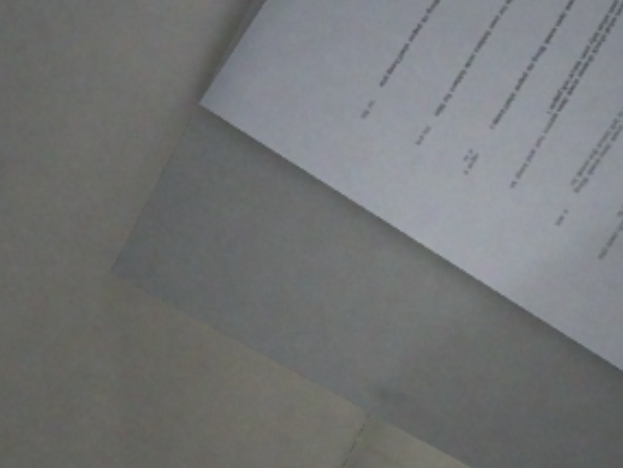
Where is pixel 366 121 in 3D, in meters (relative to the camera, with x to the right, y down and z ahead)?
(0.020, -0.039, 0.267)

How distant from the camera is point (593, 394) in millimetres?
233

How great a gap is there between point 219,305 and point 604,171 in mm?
139

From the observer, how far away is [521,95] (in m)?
0.252

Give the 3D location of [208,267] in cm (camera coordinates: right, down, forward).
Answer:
(-3.4, 1.2, 27.9)

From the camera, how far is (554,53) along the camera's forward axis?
9.87 inches

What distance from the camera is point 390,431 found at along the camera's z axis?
97.9 centimetres

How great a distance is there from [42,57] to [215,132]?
0.251ft

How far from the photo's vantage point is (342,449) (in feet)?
2.799

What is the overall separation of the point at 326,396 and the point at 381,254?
438mm

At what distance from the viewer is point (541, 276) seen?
9.49 inches

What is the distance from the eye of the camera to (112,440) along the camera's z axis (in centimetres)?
35.5

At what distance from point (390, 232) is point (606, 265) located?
0.073m

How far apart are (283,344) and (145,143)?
8.3 centimetres

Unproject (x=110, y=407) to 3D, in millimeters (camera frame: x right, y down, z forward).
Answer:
(-82, 74, 340)

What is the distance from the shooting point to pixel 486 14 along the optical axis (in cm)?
26.0

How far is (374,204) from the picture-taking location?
0.858 feet
